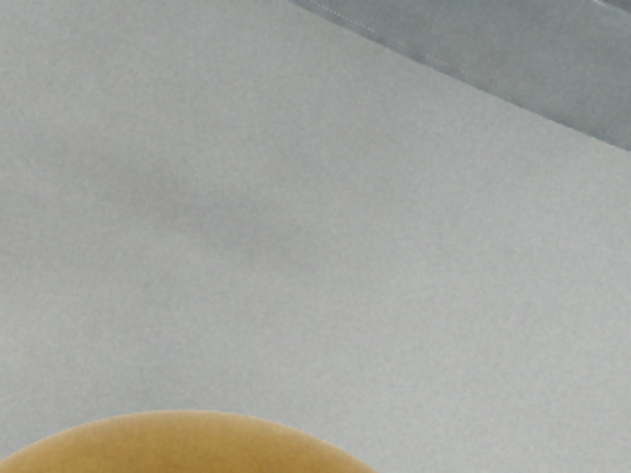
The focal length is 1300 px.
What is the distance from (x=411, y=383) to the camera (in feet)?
0.580

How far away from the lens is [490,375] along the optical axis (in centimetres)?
17.7

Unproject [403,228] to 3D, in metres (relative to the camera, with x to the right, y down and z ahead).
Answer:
(0.011, -0.001, 0.159)

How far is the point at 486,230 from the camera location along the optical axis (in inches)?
6.31

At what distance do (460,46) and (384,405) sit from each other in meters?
0.105

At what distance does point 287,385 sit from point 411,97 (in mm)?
48

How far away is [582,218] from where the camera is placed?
0.160m

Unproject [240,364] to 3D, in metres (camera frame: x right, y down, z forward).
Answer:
(-0.010, 0.017, 0.172)

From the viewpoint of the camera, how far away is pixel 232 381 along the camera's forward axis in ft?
0.571

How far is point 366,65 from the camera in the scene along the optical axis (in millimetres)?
143

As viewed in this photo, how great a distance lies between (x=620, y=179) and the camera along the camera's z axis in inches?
6.17

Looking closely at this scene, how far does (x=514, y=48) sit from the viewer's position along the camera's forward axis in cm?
8.0

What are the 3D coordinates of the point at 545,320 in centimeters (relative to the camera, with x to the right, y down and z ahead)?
(2.9, 1.1, 17.1)

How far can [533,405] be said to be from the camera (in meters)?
0.181
